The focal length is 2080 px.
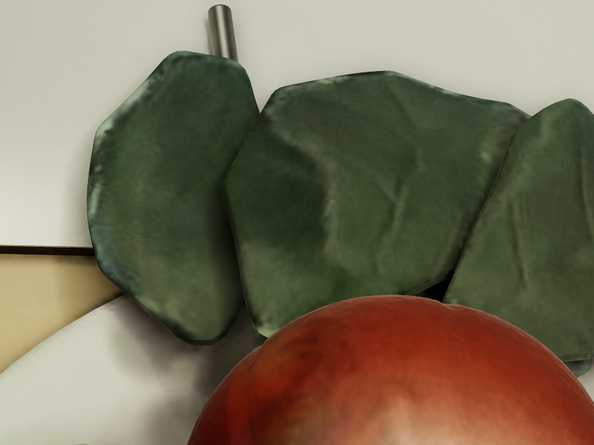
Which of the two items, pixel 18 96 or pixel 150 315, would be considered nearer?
pixel 150 315

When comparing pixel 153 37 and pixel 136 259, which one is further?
pixel 153 37

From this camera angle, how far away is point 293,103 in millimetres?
482

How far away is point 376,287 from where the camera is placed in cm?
43.8

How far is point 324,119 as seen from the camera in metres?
0.472

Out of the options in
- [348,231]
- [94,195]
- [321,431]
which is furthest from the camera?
[94,195]

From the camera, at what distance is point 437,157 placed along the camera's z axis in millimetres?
468

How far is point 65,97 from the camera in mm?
512

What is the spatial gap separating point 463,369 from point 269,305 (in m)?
0.093

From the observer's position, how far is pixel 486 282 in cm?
44.1

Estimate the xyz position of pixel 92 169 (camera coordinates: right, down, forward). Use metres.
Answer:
(-0.047, -0.012, 0.477)

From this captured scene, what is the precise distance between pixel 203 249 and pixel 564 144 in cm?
8.5

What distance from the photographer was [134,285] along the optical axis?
1.517 feet

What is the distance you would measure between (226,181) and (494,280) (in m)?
0.065

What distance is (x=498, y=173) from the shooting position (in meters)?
0.464

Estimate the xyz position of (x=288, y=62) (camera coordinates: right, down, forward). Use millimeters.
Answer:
(-2, -40, 515)

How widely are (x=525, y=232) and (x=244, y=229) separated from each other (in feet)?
0.201
